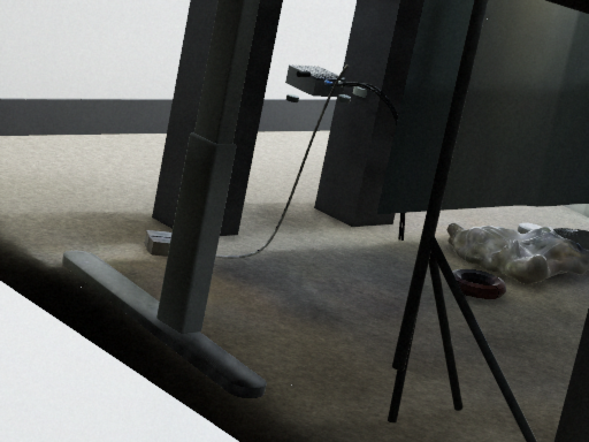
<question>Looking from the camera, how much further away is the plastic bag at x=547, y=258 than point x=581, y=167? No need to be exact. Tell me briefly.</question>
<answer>About 0.8 m further away.</answer>
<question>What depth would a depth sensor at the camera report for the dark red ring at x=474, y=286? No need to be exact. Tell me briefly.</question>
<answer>The dark red ring at x=474, y=286 sits about 3.6 m away.</answer>
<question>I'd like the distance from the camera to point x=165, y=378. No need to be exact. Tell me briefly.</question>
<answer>Maybe 2.8 m.</answer>
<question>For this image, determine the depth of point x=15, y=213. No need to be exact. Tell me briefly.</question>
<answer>Its depth is about 3.5 m.</answer>
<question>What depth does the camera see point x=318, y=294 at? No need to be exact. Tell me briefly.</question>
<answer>Its depth is about 3.4 m.</answer>
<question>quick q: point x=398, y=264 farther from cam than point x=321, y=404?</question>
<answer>yes</answer>
